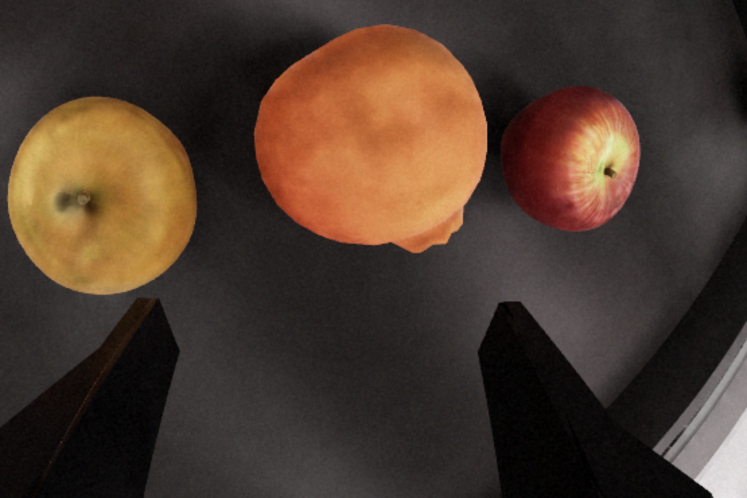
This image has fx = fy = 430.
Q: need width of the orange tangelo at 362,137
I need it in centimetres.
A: 8.7
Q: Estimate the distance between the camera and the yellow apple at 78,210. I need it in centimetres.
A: 13.8
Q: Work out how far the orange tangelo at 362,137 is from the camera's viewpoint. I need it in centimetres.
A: 13.7
